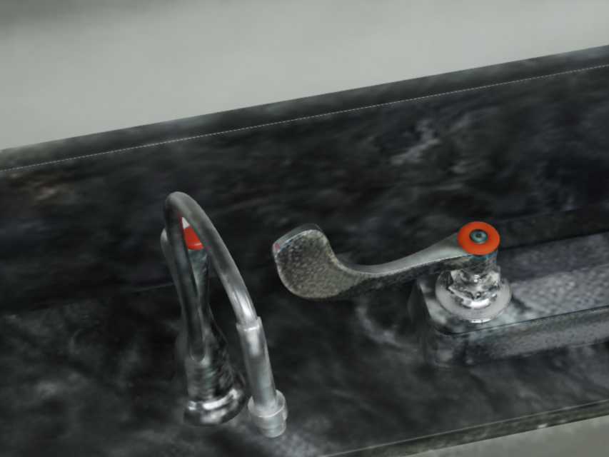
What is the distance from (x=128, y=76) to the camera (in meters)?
0.649

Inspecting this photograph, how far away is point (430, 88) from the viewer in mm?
685

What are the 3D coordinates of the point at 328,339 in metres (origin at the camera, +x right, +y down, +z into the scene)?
(0.012, 0.054, 0.715)

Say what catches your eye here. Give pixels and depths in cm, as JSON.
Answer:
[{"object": "faucet handle", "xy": [308, 271], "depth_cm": 63.5}]

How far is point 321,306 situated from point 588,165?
0.154 m

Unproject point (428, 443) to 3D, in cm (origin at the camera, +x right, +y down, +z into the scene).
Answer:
(5.8, 10.0, 68.1)

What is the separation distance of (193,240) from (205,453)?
11.3 centimetres

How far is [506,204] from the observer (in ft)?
2.468

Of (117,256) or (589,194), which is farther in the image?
(589,194)

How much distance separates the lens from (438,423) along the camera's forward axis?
68.2 cm

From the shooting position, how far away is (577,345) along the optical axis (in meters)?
0.708

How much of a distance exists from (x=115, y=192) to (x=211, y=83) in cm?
7.0

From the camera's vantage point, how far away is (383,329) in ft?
2.358

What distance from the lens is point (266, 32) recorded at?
2.125 feet

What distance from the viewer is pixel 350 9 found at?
64.9 cm

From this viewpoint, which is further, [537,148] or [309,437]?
[537,148]

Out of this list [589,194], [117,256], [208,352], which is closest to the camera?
[208,352]

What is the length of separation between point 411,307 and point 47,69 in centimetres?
21.3
